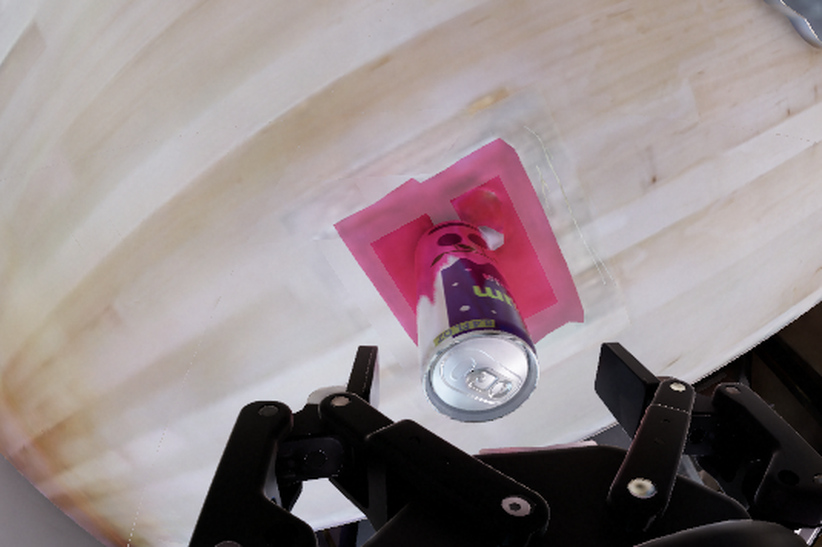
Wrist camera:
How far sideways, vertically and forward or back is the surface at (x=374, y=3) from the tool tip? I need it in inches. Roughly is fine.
2in left; 7in up; 4in forward

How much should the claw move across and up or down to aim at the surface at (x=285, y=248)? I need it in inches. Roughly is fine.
5in left; 1in up

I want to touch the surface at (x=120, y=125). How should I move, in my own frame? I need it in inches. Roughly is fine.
9in left; 5in up; 5in forward

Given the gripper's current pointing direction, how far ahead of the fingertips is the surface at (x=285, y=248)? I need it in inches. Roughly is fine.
roughly 6in

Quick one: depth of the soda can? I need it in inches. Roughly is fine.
roughly 7in

